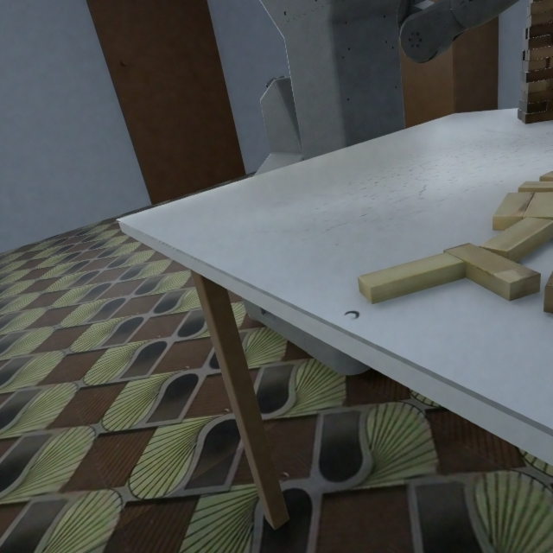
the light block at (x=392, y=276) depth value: 22.0 cm
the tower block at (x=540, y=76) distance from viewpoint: 54.5 cm
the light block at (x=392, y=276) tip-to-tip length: 5.5 cm
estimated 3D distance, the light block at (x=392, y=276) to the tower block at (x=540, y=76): 49.6 cm
